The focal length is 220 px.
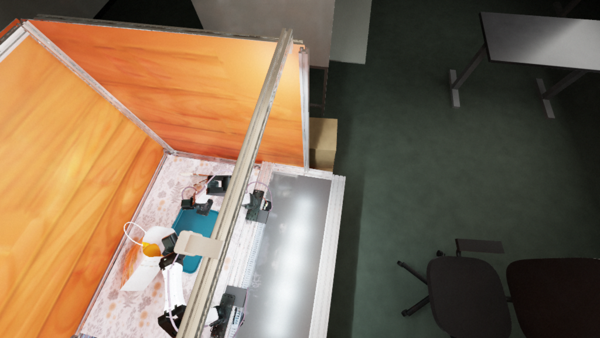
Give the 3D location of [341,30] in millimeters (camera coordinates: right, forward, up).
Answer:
(397, 2139, 1327)

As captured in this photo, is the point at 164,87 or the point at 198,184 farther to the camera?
the point at 198,184

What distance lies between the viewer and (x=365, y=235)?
2.080 metres

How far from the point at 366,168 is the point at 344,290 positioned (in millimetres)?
1187

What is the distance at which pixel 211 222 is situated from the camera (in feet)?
4.651

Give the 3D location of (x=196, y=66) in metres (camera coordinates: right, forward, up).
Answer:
(-0.408, 0.878, 0.406)

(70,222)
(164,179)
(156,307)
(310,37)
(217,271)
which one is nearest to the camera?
(217,271)

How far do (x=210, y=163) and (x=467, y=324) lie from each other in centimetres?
197.5

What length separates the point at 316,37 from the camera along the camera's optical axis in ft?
5.795

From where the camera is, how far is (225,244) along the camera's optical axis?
430 millimetres

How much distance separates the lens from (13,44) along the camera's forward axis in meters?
0.799

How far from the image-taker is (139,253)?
108.6cm

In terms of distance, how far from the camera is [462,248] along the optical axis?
1.362m

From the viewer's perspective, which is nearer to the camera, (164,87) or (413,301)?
(164,87)

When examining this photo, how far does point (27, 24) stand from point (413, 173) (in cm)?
271.6

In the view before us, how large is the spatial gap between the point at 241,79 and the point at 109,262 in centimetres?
139.8

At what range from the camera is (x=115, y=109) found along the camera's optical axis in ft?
4.115

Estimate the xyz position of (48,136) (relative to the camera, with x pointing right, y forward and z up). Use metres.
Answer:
(-1.109, 0.983, 0.144)

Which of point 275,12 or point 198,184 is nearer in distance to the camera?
point 198,184

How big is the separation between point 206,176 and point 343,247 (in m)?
1.342

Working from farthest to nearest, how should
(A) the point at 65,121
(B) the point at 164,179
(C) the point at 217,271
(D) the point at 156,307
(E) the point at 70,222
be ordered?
(B) the point at 164,179 → (D) the point at 156,307 → (E) the point at 70,222 → (A) the point at 65,121 → (C) the point at 217,271

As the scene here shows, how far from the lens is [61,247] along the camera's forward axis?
43.29 inches

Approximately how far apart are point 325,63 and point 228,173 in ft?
4.200
